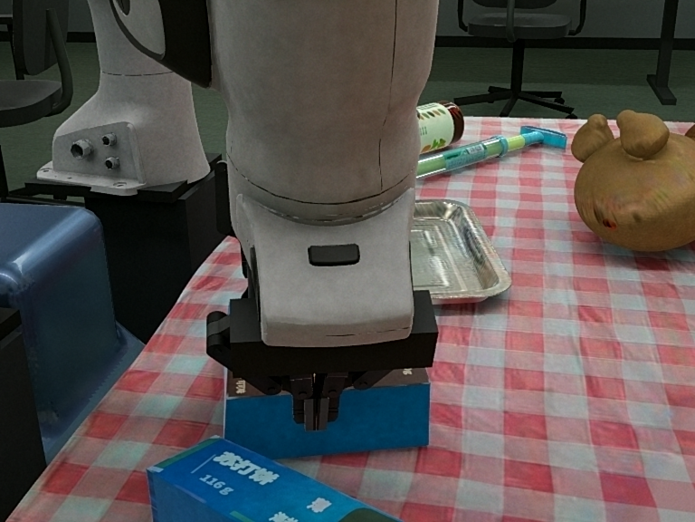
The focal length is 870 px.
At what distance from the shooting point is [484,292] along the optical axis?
0.777m

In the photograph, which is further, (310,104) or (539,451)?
(539,451)

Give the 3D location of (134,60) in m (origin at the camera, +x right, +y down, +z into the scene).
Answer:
(-0.256, -0.241, 1.051)

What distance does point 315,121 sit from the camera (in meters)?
0.336

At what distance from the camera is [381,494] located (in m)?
0.552

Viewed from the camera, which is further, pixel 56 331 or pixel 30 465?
pixel 56 331

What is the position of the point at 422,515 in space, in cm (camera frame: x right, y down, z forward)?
(4.6, 15.5, 53.3)

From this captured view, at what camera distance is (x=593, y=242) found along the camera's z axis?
36.67 inches

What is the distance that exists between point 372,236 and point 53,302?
0.597 metres

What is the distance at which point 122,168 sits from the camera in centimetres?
109.7

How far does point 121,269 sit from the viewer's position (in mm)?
1152

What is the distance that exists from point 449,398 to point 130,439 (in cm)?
23.3

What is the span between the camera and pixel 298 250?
0.366 meters

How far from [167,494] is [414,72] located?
29.1 centimetres

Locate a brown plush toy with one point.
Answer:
(645, 188)

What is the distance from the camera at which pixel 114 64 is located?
1.060 metres

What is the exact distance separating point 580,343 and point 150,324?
0.641 meters

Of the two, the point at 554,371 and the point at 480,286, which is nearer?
the point at 554,371
